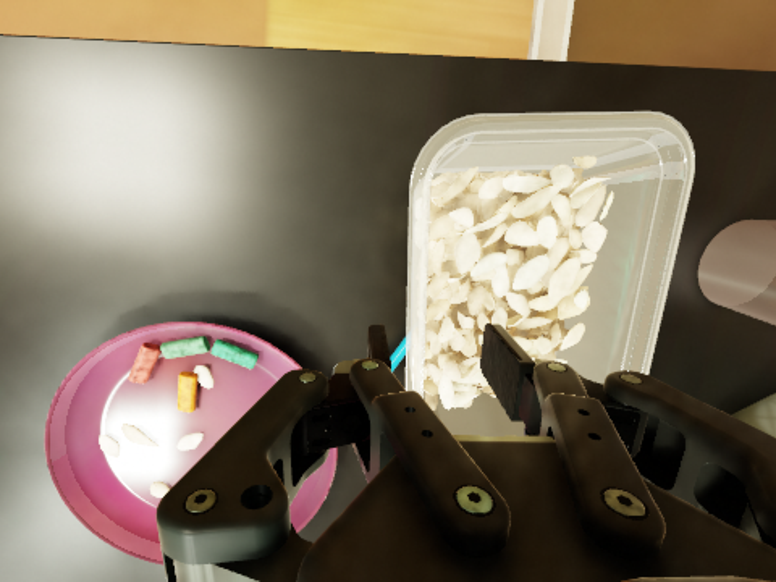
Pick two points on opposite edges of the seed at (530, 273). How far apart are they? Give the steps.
True size ~ 2.5 cm
Endpoints: (515, 289), (547, 257)
Apparent size = sqrt((547 - 515)**2 + (289 - 257)**2) = 45 px
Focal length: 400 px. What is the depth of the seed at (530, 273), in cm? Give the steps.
Distance = focal length * true size / apparent size = 400 * 2.5 / 45 = 22.2 cm
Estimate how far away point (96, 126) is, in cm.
23.3
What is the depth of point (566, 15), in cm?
77.5
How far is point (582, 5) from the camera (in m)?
0.745
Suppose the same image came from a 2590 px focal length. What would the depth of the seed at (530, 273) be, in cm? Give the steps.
Distance = focal length * true size / apparent size = 2590 * 2.5 / 45 = 143.9 cm
